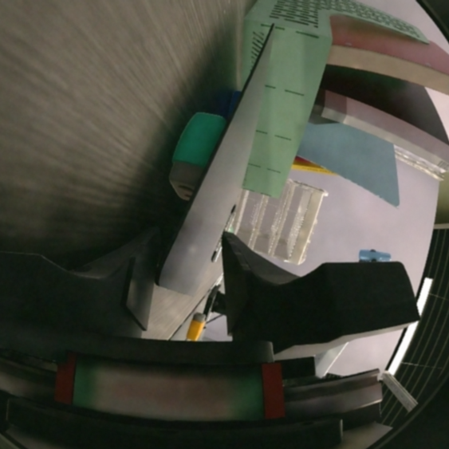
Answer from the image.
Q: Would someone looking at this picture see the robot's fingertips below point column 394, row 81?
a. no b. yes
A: b
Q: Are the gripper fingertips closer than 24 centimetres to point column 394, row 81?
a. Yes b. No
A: b
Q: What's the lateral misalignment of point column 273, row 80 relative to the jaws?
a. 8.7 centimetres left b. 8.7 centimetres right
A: b
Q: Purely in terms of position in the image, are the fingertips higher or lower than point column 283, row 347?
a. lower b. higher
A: b
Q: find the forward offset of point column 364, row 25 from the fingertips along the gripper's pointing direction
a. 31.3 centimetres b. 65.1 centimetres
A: a
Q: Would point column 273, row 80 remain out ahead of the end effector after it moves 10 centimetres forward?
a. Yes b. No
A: a
